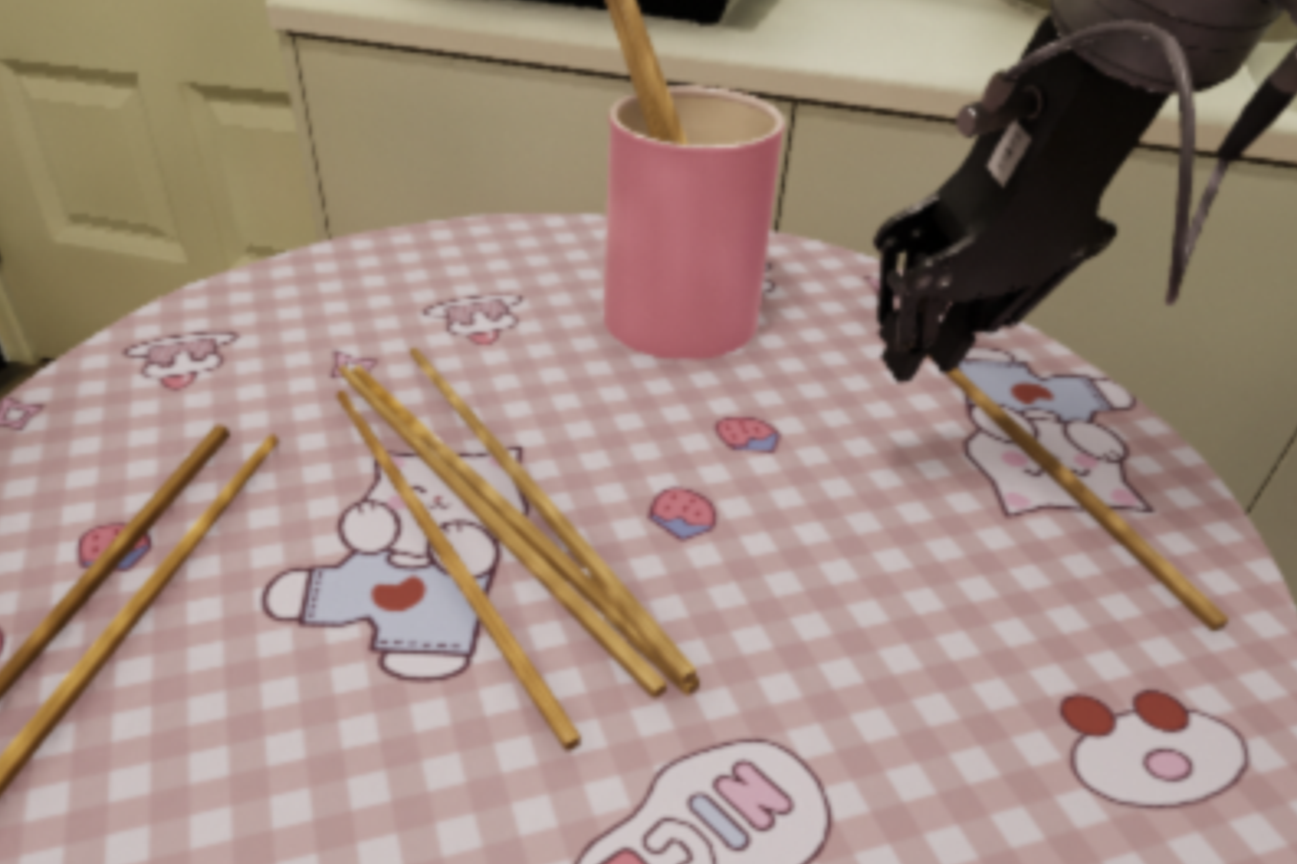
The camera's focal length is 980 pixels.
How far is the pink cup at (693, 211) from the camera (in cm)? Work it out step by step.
True size ≈ 13.8 cm
Edge pixels: (689, 360), (697, 85)
Apparent size = √((697 - 689)² + (360 - 85)²) = 275 px
Depth = focal length × true size / apparent size = 980 × 13.8 / 275 = 49.2 cm
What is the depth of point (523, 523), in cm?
40.9
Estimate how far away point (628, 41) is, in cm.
47.3
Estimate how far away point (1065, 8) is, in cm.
27.2
